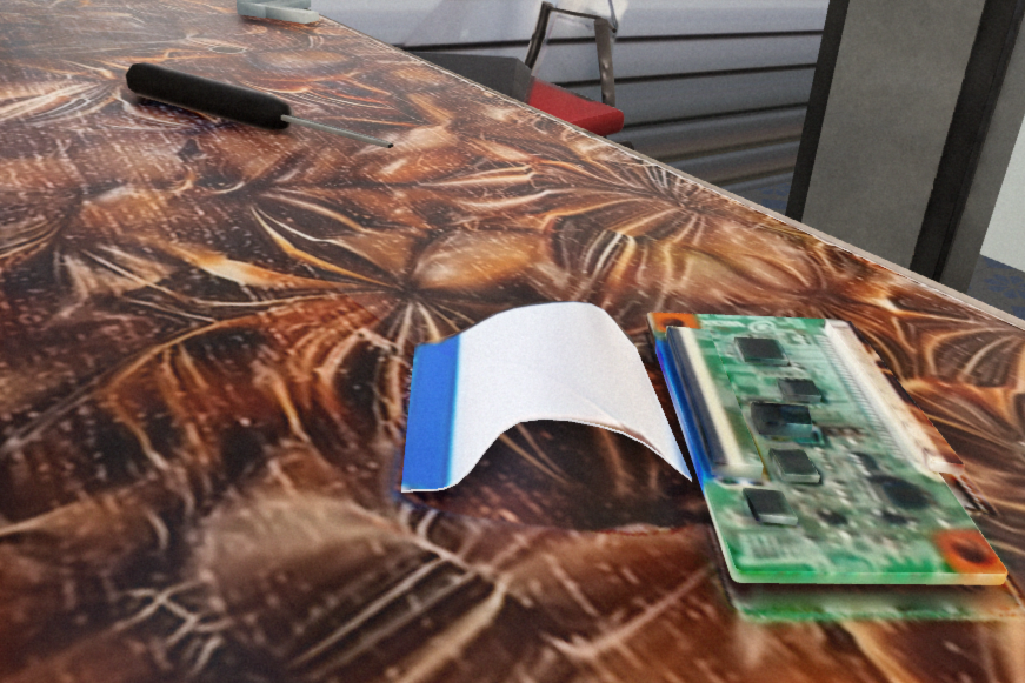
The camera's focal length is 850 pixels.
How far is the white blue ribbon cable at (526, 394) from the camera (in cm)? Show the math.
Physical size ≈ 3.3 cm
Endpoints: (409, 399), (654, 389)
Apparent size = √((654 − 409)² + (399 − 389)²) = 245 px
Distance = focal length × physical size / apparent size = 850 × 3.3 / 245 = 11.4 cm
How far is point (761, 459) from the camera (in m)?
0.107
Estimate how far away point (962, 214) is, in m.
0.653
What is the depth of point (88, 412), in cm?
10.5
